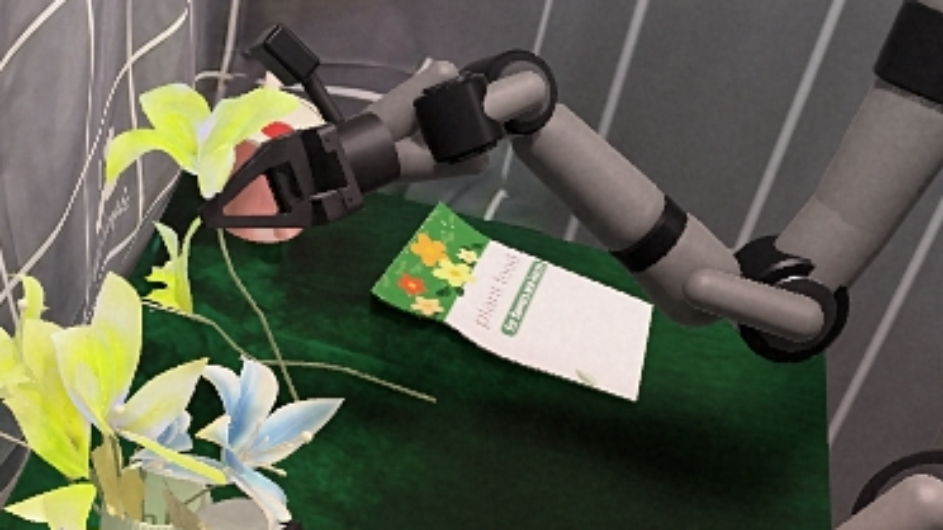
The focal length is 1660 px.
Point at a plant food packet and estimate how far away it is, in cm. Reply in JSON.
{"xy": [546, 318], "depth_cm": 156.4}
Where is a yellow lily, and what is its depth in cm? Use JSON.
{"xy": [171, 112], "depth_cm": 116.5}
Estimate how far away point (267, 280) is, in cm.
157.8
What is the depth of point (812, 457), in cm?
148.9
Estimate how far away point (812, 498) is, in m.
1.447
